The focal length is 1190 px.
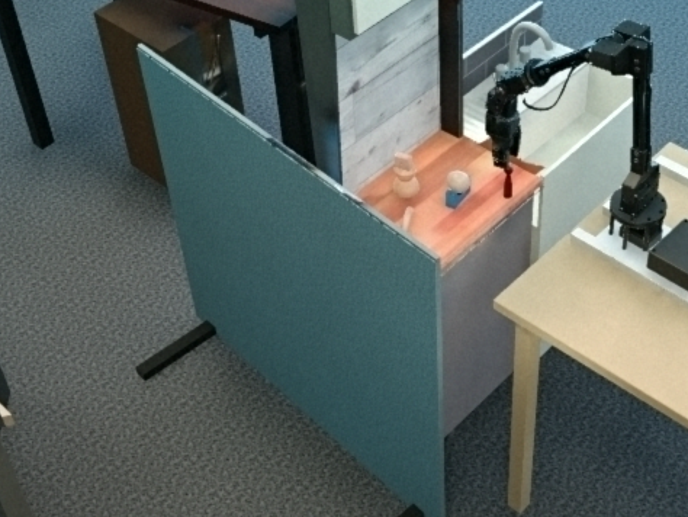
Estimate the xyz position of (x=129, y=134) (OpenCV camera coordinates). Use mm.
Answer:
(-534, -310, 2999)

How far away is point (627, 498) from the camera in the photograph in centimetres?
229.3

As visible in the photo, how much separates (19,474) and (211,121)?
85.4 centimetres

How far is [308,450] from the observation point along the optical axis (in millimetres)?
2427

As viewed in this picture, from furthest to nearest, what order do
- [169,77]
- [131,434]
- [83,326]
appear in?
[83,326], [131,434], [169,77]

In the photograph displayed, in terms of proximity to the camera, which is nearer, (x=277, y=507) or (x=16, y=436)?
(x=277, y=507)

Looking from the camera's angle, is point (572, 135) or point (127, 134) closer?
point (572, 135)

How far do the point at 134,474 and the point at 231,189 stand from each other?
0.634 metres

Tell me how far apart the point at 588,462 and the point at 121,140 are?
4.995 ft

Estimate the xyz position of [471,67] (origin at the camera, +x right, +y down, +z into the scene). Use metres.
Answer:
(0.249, -0.374, 2.316)

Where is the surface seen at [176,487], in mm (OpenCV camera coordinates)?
(-328, 448, 2390)

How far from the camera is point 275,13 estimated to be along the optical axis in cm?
242.2

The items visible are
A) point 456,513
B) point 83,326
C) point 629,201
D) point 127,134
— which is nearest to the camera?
point 629,201

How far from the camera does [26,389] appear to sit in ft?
8.505

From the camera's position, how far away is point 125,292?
2.775 meters

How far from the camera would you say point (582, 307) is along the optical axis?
6.231 feet

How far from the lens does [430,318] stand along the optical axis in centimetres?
185.7

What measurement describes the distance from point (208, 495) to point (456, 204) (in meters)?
0.769

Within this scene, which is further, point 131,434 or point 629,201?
point 131,434

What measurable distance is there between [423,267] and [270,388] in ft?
2.771

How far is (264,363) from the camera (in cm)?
252.9

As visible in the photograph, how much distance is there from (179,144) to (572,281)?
0.803 metres

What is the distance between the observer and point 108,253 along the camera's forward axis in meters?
2.870
